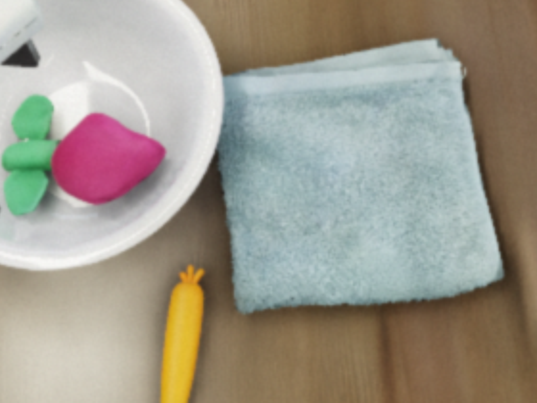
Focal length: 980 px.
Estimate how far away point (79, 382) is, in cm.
63.1
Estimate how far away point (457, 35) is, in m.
0.70
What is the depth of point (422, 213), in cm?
63.4
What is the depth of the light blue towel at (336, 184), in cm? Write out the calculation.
Real size ≈ 16.8 cm
Edge pixels: (226, 203), (477, 161)
Apparent size = sqrt((477 - 226)^2 + (203 - 161)^2) = 254 px
Depth = focal length * real size / apparent size = 980 * 16.8 / 254 = 64.8 cm
